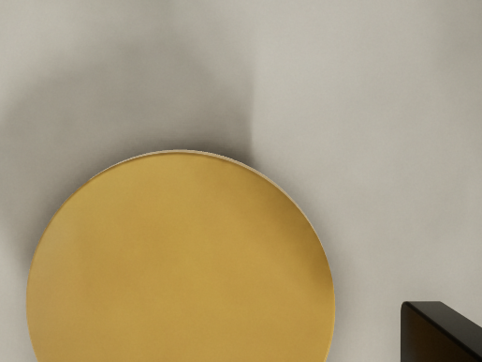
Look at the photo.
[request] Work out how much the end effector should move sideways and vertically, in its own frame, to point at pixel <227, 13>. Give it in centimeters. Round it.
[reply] It's 1cm right and 8cm up in the gripper's frame.
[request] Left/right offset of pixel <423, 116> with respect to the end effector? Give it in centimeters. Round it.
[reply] Best guess: 6cm right.
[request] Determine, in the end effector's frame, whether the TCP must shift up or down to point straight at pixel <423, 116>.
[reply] Move the gripper up.
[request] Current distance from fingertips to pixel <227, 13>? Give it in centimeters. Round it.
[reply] About 8cm.
